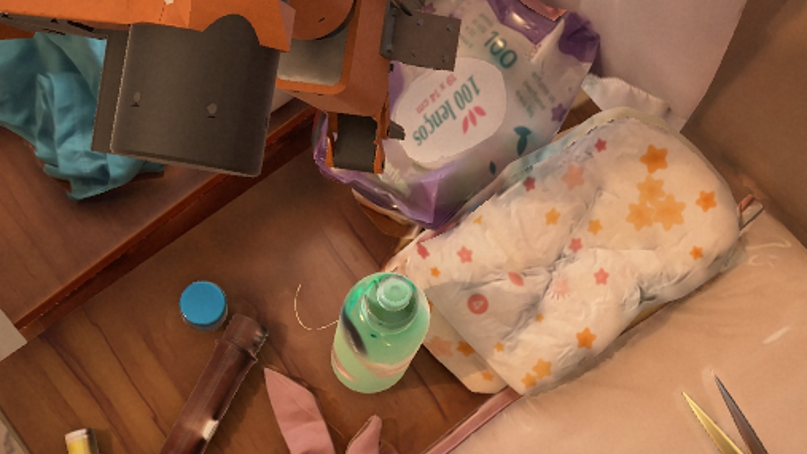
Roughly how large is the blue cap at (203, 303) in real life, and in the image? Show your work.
True size: about 3.6 cm
Opposite edges: (203, 280), (203, 332)
Apparent size = 332 - 280 = 52 px
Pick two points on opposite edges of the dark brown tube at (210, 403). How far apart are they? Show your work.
True size: about 2.6 cm
Opposite edges: (191, 393), (225, 411)
Apparent size = sqrt((225 - 191)^2 + (411 - 393)^2) = 38 px
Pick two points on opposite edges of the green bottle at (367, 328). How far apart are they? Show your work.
True size: about 5.3 cm
Opposite edges: (339, 317), (418, 348)
Apparent size = sqrt((418 - 339)^2 + (348 - 317)^2) = 85 px
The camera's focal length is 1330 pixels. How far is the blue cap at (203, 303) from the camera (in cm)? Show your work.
Depth = focal length * true size / apparent size = 1330 * 3.6 / 52 = 92.1 cm
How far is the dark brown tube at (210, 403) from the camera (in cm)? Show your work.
Depth = focal length * true size / apparent size = 1330 * 2.6 / 38 = 91.0 cm
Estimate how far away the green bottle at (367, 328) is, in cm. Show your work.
Depth = focal length * true size / apparent size = 1330 * 5.3 / 85 = 82.9 cm
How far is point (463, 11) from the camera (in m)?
0.975
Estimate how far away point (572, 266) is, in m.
0.884
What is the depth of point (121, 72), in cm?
48.0
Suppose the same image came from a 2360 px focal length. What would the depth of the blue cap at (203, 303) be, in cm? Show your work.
Depth = focal length * true size / apparent size = 2360 * 3.6 / 52 = 163.4 cm
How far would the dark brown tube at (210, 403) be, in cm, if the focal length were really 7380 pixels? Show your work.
Depth = focal length * true size / apparent size = 7380 * 2.6 / 38 = 504.9 cm
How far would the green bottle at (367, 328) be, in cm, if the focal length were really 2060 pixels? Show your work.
Depth = focal length * true size / apparent size = 2060 * 5.3 / 85 = 128.4 cm
